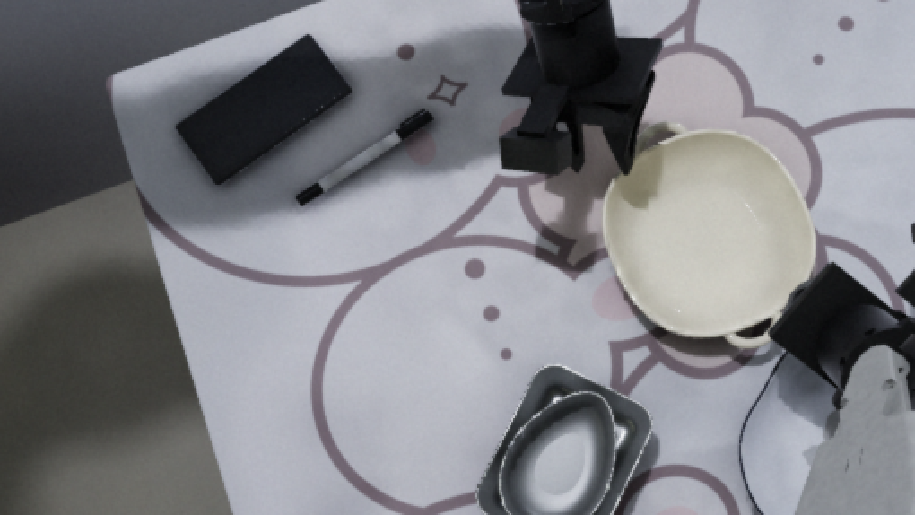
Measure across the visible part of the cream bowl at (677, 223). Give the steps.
Real size: about 17.3 cm
Edge pixels: (655, 322), (761, 143)
Size in the image = sqrt((761 - 655)^2 + (322 - 143)^2) = 208 px
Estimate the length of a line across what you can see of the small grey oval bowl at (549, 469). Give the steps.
Real size: about 8.4 cm
Edge pixels: (524, 425), (601, 502)
Size in the image = sqrt((601 - 524)^2 + (502 - 425)^2) = 109 px
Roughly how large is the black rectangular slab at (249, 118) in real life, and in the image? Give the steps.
Real size: about 14.9 cm
Edge pixels: (195, 156), (331, 61)
Size in the image = sqrt((331 - 195)^2 + (156 - 61)^2) = 166 px
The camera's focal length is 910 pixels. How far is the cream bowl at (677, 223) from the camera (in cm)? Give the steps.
Depth = focal length * real size / size in the image = 910 * 17.3 / 208 = 75.7 cm
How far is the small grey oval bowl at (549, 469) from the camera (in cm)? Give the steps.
Depth = focal length * real size / size in the image = 910 * 8.4 / 109 = 70.1 cm
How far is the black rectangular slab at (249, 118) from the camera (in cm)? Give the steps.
Depth = focal length * real size / size in the image = 910 * 14.9 / 166 = 81.7 cm
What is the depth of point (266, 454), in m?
0.77
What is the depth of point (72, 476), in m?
1.51
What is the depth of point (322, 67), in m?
0.82
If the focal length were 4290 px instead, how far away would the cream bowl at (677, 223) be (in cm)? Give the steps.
Depth = focal length * real size / size in the image = 4290 * 17.3 / 208 = 356.8 cm
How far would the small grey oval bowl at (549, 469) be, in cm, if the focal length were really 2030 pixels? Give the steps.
Depth = focal length * real size / size in the image = 2030 * 8.4 / 109 = 156.4 cm
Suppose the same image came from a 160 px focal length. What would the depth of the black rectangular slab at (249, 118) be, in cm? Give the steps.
Depth = focal length * real size / size in the image = 160 * 14.9 / 166 = 14.4 cm
